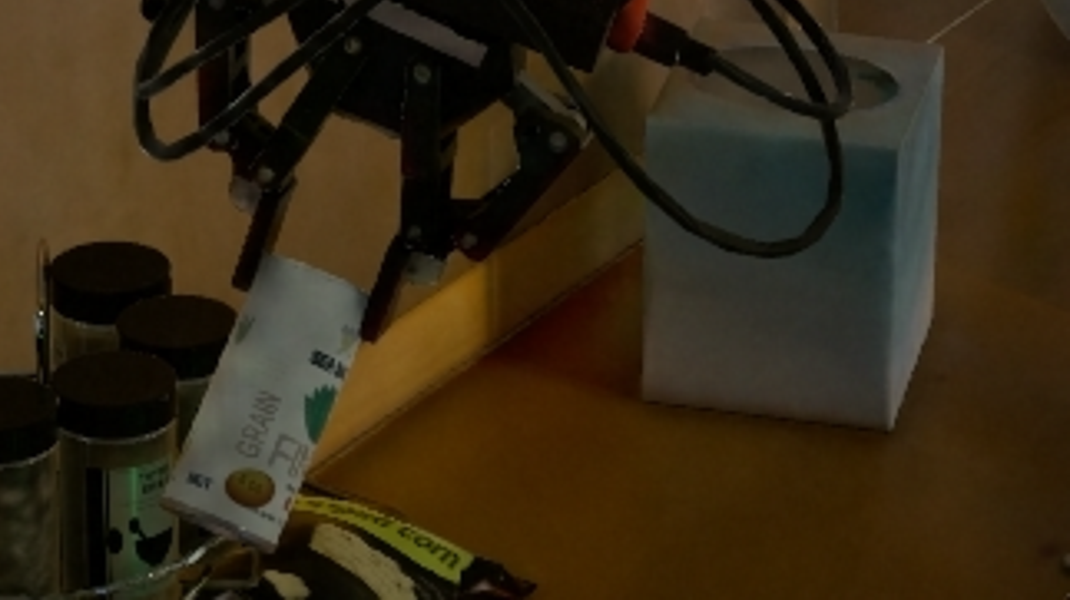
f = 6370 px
Width across the white cylindrical container at [313, 343], please. Reply in plain English.

roughly 0.04 meters

Report the longest visible dimension of the white cylindrical container at [313, 343]. Reply in plain English.

Looks like 0.09 meters.

What depth would a depth sensor at the camera report for the white cylindrical container at [313, 343]? Reply in plain English.

Roughly 2.10 meters.

